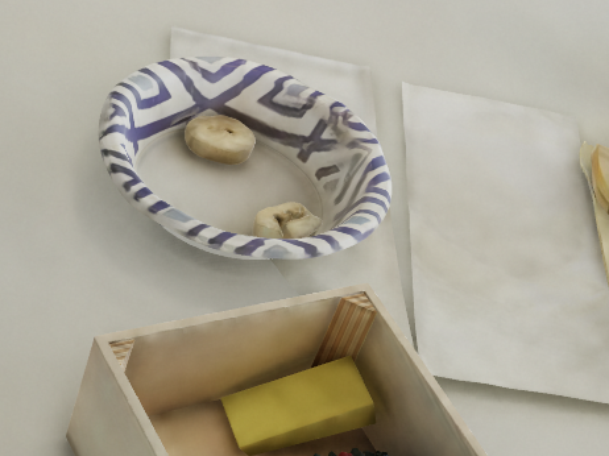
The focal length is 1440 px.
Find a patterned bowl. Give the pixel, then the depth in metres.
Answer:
[330,165], 0.760 metres

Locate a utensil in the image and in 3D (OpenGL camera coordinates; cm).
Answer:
[608,239], at (16.8, -0.6, -80.2)

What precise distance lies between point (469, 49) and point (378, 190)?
0.228 meters

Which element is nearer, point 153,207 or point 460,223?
point 153,207

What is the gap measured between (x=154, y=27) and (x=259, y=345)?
287 mm

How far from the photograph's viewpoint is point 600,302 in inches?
30.10

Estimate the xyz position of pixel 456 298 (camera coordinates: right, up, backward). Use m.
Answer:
(0.077, -0.036, -0.735)

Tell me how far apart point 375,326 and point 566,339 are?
0.495 ft

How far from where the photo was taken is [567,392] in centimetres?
69.9

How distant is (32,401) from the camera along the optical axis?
2.004ft

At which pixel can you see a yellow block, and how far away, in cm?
[264, 407], 62.3 cm

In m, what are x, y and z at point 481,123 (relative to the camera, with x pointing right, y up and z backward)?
(0.105, 0.062, -0.856)

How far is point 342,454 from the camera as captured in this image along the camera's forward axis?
2.055 ft

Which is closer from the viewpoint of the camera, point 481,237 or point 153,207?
point 153,207

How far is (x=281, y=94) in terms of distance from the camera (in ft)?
2.534

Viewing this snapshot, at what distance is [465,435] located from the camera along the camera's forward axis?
0.582 m

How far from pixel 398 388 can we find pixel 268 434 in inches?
2.32

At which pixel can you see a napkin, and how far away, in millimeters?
[542, 298], 754 millimeters

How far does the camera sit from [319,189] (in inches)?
29.93

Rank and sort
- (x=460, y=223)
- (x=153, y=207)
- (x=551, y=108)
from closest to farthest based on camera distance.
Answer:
1. (x=153, y=207)
2. (x=460, y=223)
3. (x=551, y=108)

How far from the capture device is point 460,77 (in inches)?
35.12
